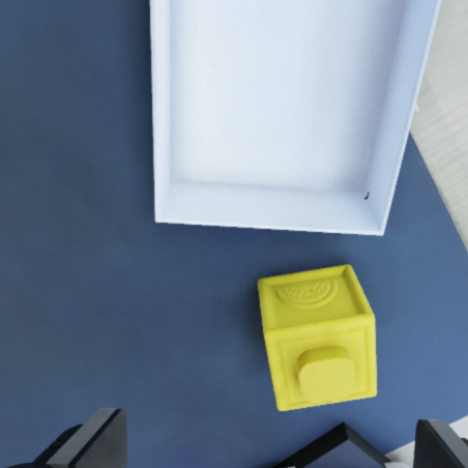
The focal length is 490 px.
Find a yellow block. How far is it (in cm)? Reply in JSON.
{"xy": [323, 359], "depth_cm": 22.1}
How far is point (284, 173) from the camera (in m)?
0.23
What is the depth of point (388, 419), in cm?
33.4
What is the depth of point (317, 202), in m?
0.23
